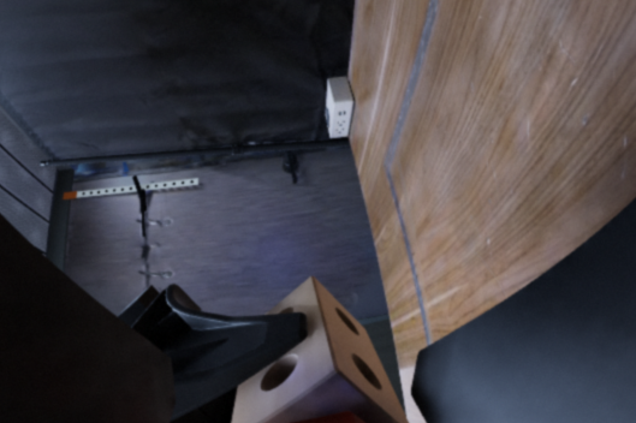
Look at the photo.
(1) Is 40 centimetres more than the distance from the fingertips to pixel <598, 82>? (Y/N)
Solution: Y
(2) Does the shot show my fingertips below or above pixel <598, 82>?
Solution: below
